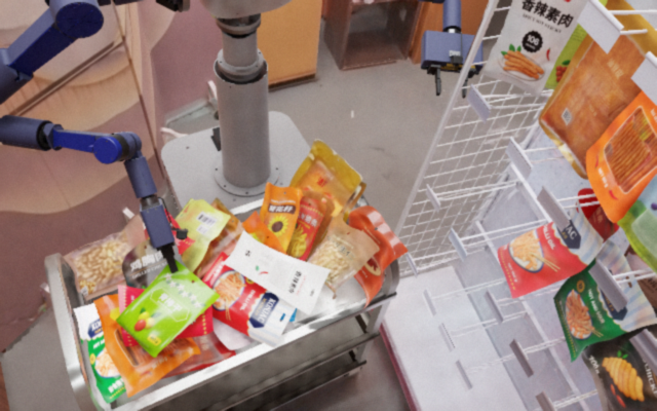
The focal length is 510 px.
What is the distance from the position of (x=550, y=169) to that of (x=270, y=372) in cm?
95.8

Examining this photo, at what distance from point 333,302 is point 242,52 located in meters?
0.736

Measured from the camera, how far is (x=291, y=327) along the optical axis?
125.7 centimetres

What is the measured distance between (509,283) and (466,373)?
407 mm

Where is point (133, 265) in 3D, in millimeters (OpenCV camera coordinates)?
(-463, 143, 1207)

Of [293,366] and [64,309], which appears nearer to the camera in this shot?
[64,309]

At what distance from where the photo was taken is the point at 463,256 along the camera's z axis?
1.253 meters

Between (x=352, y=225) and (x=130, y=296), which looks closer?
(x=130, y=296)

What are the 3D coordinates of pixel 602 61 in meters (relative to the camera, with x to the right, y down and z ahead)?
(0.471, -0.248, 0.872)

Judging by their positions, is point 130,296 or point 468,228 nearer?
point 130,296

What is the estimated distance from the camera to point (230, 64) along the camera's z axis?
1467 millimetres

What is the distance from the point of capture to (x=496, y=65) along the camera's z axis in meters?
1.038

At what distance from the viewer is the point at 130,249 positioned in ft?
4.136

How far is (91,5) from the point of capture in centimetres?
93.1

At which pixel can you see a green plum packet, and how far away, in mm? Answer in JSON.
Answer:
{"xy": [170, 307], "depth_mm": 1110}

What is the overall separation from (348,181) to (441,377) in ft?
2.733

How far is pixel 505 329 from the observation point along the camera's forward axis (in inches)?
67.42

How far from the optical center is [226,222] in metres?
1.290

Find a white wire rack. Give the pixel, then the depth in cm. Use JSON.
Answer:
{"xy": [471, 308], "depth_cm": 186.1}
